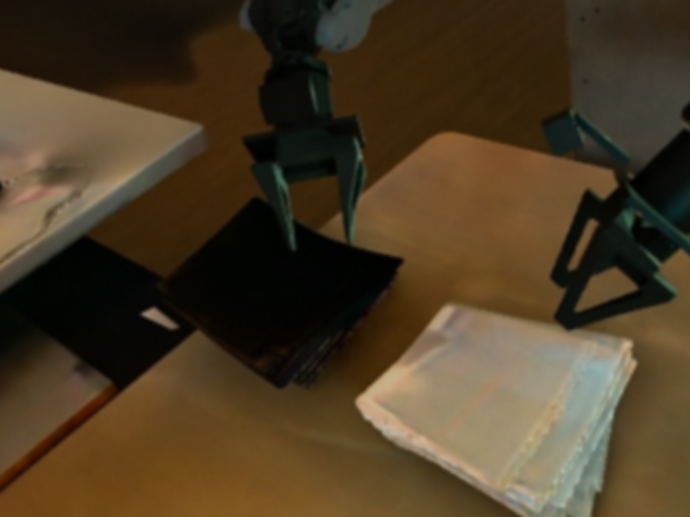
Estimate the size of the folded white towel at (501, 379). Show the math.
True size ~ 15.9 cm
Edges: (421, 332), (587, 429)
Apparent size = sqrt((587 - 421)**2 + (429 - 332)**2) = 192 px
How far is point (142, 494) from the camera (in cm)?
75.0
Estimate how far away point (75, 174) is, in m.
1.230
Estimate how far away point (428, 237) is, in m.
0.923
